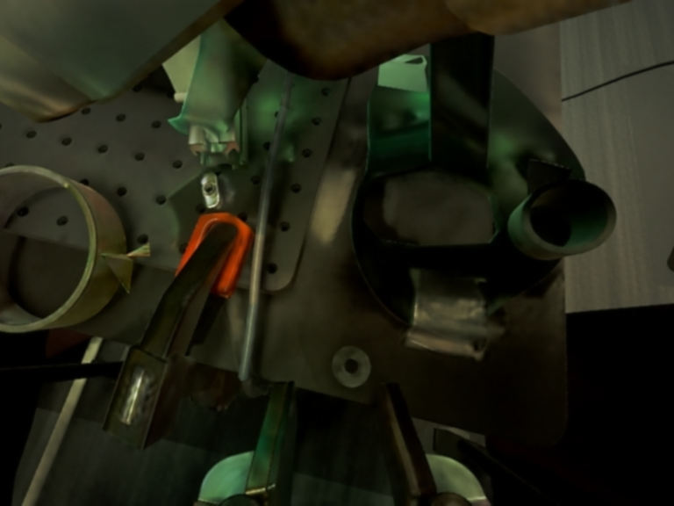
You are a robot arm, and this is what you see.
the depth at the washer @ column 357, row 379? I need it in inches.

6 in

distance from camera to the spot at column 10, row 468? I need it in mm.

756 mm

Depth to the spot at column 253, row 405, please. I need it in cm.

90 cm

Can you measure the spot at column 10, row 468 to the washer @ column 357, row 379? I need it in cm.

121 cm

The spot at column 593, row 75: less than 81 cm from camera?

no

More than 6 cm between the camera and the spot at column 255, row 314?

yes

